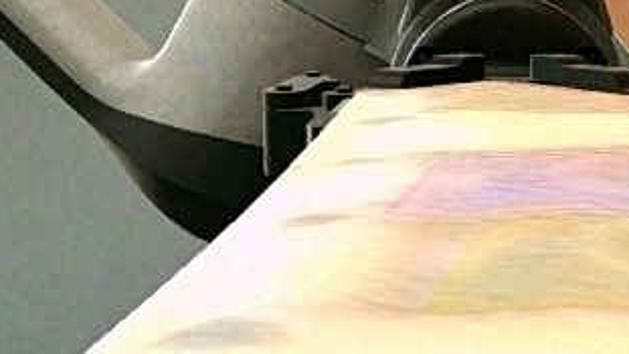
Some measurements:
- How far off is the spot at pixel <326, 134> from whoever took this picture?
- That's 28.8 centimetres.
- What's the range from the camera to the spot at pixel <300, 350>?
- 12.3 centimetres or so.
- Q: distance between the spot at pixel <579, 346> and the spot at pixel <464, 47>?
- It comes to 32.5 centimetres.
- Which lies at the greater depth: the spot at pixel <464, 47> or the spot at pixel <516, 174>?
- The spot at pixel <464, 47> is farther.
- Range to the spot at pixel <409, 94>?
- About 35.0 centimetres.
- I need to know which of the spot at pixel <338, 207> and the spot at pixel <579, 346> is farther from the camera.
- The spot at pixel <338, 207> sits farther back.
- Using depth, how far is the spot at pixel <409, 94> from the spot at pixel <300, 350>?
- Best guess: 23.2 centimetres.
